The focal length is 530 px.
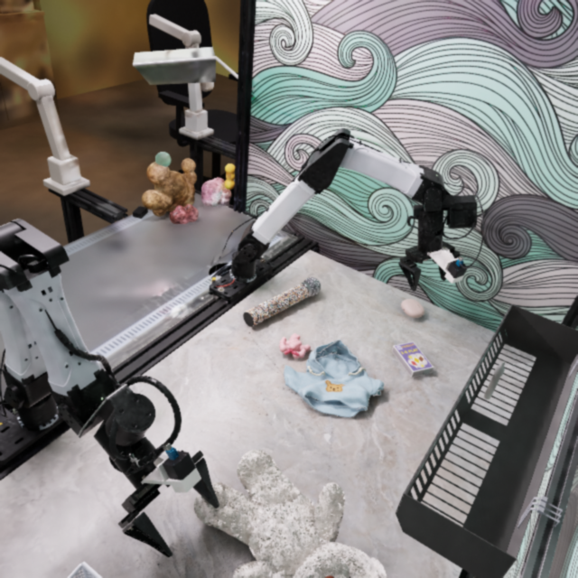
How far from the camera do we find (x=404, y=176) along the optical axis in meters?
1.145

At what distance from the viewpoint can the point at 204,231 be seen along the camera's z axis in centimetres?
158.7

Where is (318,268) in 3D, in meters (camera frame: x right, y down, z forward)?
(0.083, -0.057, 1.492)

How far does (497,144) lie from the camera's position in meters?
1.188

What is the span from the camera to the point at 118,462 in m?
0.772

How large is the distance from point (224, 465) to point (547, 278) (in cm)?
86.7

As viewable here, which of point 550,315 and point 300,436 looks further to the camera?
point 550,315

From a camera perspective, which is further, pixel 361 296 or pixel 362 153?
pixel 361 296

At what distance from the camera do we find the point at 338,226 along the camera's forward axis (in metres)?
1.542

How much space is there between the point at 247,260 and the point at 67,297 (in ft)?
1.465

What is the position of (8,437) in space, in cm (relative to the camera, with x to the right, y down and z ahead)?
(-49.3, 26.1, 92.8)

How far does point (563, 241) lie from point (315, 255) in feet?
2.120

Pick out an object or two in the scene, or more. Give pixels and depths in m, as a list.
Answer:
- small patterned flat box (408, 357): 1.207 m
- speckled cylinder (250, 317): 1.242 m
- light blue hooded jacket (341, 384): 1.127 m
- brown plush toy (166, 187): 1.572 m
- pink plush toy (219, 193): 1.700 m

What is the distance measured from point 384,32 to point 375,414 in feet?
2.816

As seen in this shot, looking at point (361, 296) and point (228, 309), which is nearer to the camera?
point (228, 309)

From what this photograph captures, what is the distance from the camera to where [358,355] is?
1222 millimetres

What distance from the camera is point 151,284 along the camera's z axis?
4.441ft

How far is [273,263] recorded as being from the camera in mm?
1492
